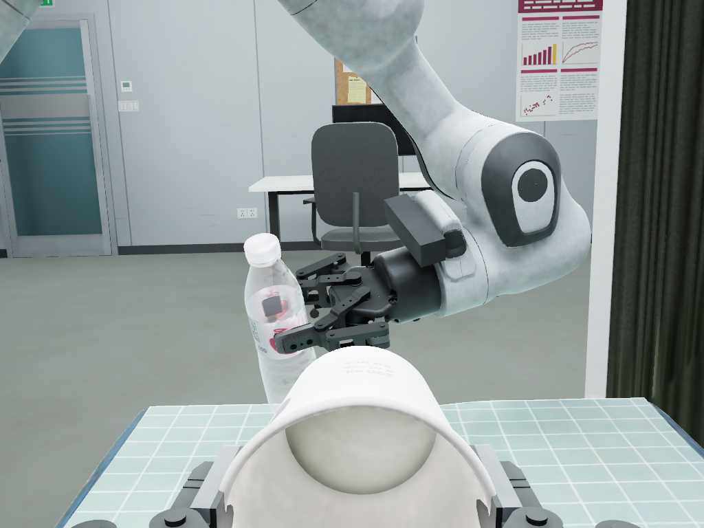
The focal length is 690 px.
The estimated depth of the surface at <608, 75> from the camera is 127 centimeters.
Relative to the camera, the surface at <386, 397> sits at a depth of 18 centimeters.
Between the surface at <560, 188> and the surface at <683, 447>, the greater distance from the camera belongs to the surface at <683, 447>.
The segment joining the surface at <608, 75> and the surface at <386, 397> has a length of 125 centimeters.
